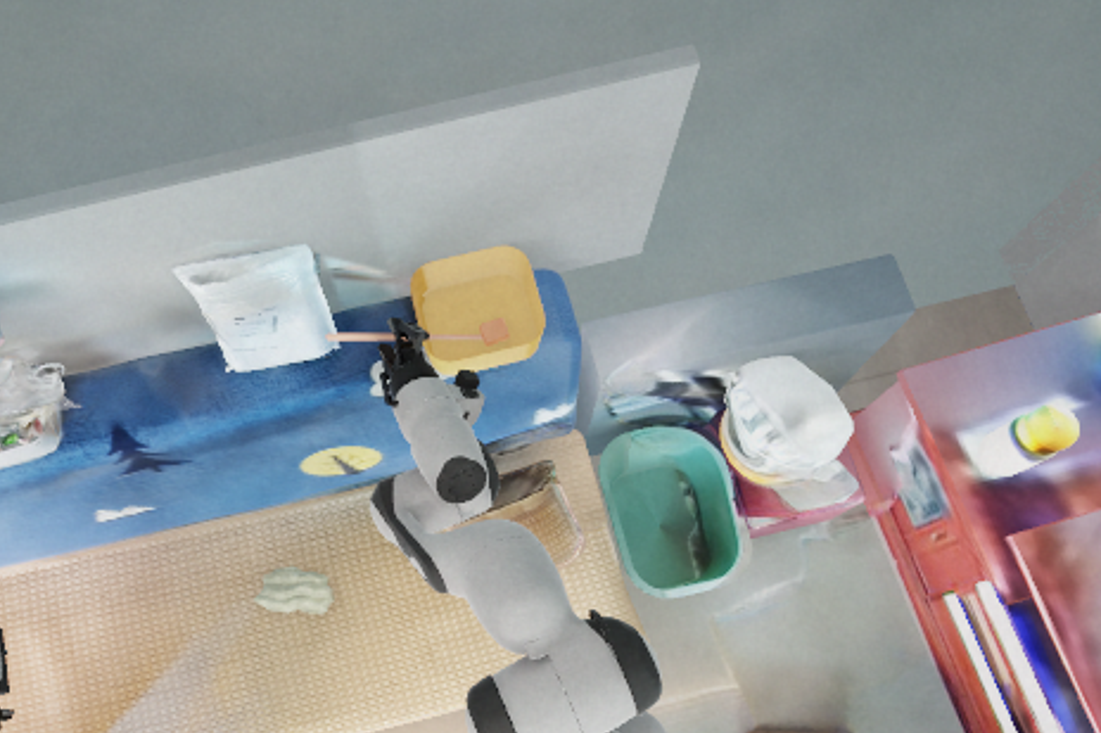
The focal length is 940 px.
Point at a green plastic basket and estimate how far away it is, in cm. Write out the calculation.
Location: (682, 506)
Endpoints: (651, 427), (698, 592)
Apparent span = √((698 - 651)² + (592 - 427)²) = 172 px
True span ≈ 38.0 cm
Depth = focal length · true span / apparent span = 940 · 38.0 / 172 = 207.7 cm
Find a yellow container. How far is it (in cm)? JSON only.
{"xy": [456, 285], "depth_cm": 160.5}
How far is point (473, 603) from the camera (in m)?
1.055
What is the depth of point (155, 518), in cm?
182.9
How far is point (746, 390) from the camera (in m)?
1.915
